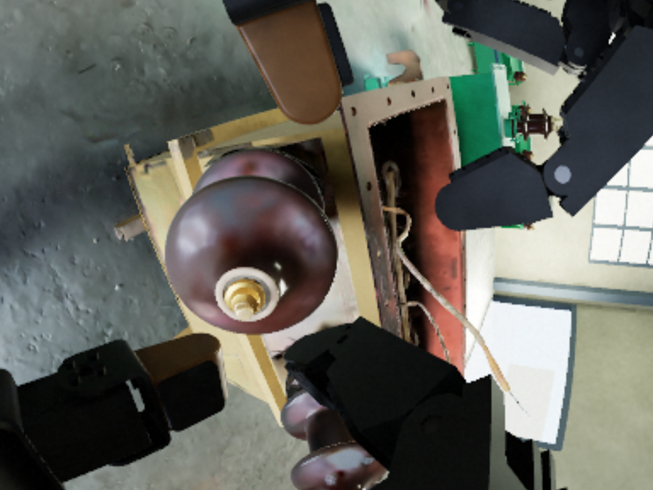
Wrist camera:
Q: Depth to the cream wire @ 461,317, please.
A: 261 mm.
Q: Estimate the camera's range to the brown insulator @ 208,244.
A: 235 mm.
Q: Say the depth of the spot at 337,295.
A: 562 mm.
